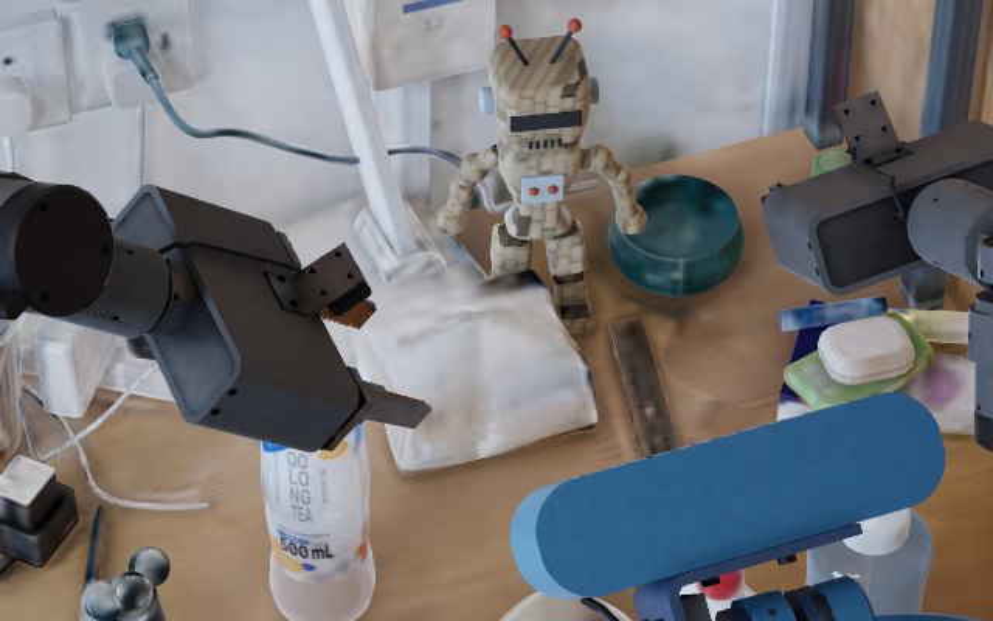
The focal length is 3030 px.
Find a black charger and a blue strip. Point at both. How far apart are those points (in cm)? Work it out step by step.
Black charger: at (30, 527), depth ≈ 181.9 cm
Blue strip: at (810, 312), depth ≈ 193.5 cm
Gap across the image ≈ 49.7 cm
Depth gap = 193.5 − 181.9 = 11.6 cm
Distance = √(gap across the image² + depth gap²) = √(49.7² + 11.6²) = 51.0 cm
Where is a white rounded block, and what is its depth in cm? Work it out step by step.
Location: (843, 346)
Edges: (821, 359), (910, 341)
Apparent span = √((910 − 821)² + (359 − 341)²) = 91 px
Physical span ≈ 5.7 cm
Depth = focal length × physical span / apparent span = 3030 × 5.7 / 91 = 189.8 cm
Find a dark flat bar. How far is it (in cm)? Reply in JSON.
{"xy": [624, 342], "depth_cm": 196.0}
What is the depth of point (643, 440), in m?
1.901
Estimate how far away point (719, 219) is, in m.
1.994
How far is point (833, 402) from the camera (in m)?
1.877
